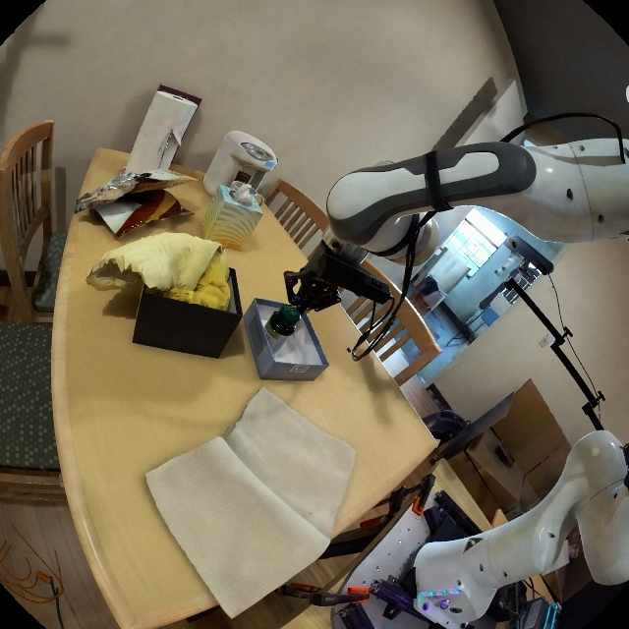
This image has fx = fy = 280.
The z-distance from the camera to the black box at (152, 320) is 0.363 m.
Of pixel (144, 42) and the beige-grey cloth at (234, 527), nearest the camera position is the beige-grey cloth at (234, 527).
The image puts pixel (447, 123) at a depth of 1.495 m.
The distance of the open snack bag at (124, 209) from pixel (559, 173) is about 0.745 m.
The image puts the open snack bag at (124, 209) at a depth of 0.510 m.
Comparing the yellow cloth at (203, 282) with pixel (309, 203), the object at greater depth is pixel (309, 203).
The image puts pixel (559, 173) at a depth of 0.173 m.
As far as I can tell, the chair at (429, 348) is 0.843 m from the camera.
